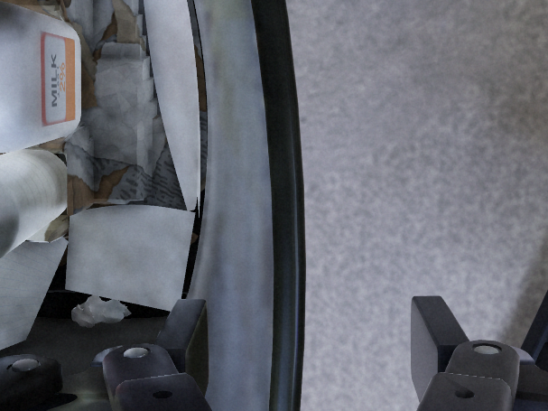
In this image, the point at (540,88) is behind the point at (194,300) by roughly 593 mm.
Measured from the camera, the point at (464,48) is 759 mm away.
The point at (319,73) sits 751 mm from the camera.
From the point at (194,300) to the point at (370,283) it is 624 mm.
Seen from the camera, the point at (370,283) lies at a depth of 788 mm.
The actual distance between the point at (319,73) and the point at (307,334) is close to 272 mm.
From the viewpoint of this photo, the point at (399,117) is 764 mm away.
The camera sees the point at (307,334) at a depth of 790 mm.
